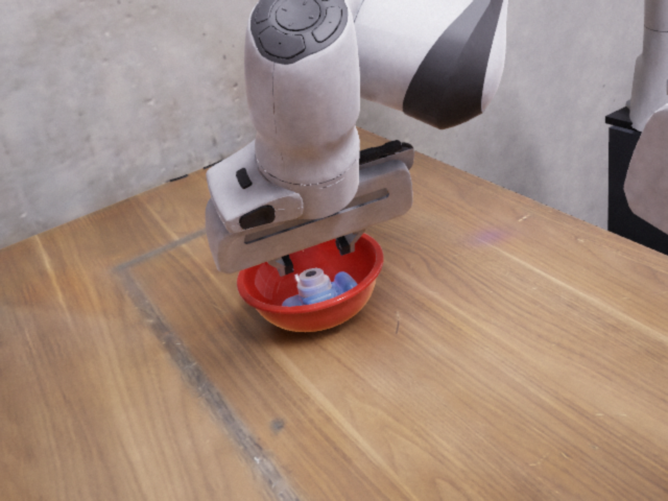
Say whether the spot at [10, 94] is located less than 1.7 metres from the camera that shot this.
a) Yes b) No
a
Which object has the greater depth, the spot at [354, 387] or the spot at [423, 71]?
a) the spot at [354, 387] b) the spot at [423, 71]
a
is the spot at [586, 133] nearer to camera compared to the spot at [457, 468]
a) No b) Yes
a
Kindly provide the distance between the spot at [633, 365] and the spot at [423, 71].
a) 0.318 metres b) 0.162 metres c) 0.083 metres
a
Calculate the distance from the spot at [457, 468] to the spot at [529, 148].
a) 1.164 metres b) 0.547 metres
a
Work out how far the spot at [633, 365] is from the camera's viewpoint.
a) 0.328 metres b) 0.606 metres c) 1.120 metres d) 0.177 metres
b
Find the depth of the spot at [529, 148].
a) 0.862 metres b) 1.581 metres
b
